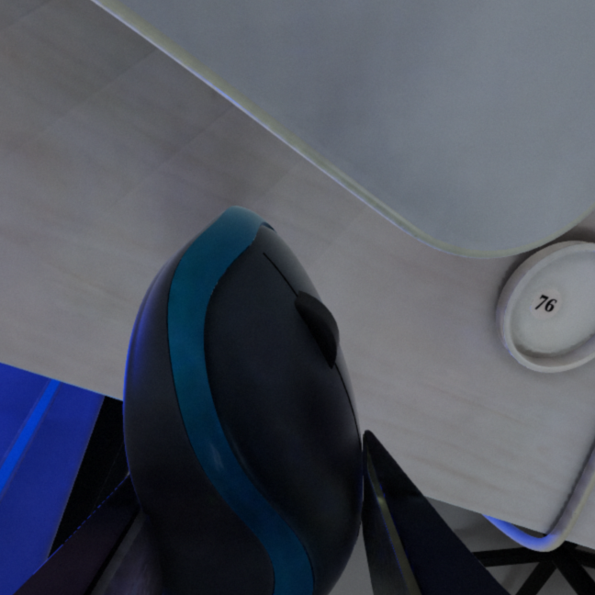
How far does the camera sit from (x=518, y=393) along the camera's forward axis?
26.1 centimetres

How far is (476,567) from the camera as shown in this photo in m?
0.070

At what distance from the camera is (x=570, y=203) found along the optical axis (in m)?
0.160

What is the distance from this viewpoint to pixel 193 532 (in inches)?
3.22

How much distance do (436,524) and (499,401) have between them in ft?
0.665

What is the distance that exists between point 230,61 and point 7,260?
0.126 m

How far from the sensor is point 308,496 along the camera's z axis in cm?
7.7

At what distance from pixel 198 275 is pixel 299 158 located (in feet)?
0.461

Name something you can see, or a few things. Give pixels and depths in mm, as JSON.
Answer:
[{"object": "white round lid", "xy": [544, 324], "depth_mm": 246}, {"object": "computer mouse", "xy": [203, 333], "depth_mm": 66}]

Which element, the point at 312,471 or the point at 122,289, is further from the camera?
the point at 122,289

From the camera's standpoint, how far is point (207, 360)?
0.215ft

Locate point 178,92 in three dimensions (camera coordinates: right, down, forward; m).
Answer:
(-0.044, -0.076, 0.182)

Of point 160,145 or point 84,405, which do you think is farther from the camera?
point 84,405

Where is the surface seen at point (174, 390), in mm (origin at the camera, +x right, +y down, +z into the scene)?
(-16, 12, 64)

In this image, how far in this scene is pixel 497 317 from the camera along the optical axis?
0.784 ft

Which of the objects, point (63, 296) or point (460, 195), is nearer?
point (460, 195)

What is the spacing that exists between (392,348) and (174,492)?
17.7 cm

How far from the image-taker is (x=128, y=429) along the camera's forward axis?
0.233 feet
